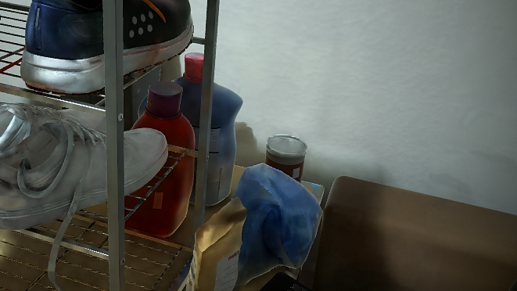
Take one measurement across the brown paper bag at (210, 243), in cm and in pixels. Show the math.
Physical size ≈ 6.9 cm
Edge pixels: (194, 241), (240, 247)
Apparent size = √((240 − 194)² + (247 − 241)²) = 46 px
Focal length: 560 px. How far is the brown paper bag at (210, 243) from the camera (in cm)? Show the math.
Depth = focal length × physical size ÷ apparent size = 560 × 6.9 ÷ 46 = 84.0 cm
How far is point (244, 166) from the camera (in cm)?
135.0
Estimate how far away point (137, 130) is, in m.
0.880
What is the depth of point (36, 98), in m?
0.621
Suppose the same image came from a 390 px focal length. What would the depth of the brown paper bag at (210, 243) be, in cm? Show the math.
Depth = focal length × physical size ÷ apparent size = 390 × 6.9 ÷ 46 = 58.5 cm
